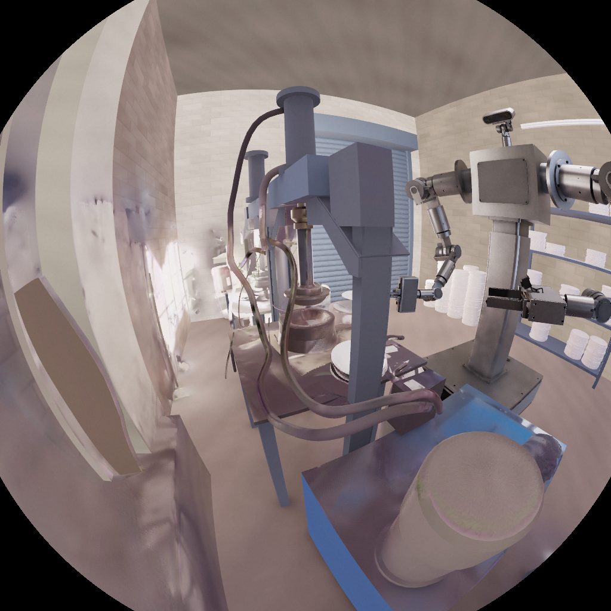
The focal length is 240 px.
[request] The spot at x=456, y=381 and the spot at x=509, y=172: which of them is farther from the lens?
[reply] the spot at x=456, y=381
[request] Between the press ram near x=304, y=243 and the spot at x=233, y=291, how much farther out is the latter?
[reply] around 487 mm
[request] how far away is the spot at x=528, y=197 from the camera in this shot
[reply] around 531 mm
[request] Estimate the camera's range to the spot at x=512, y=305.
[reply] around 362 mm
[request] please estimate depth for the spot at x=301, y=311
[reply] around 934 mm
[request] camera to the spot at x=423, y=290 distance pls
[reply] around 1041 mm
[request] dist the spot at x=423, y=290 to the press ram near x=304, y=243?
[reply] around 638 mm
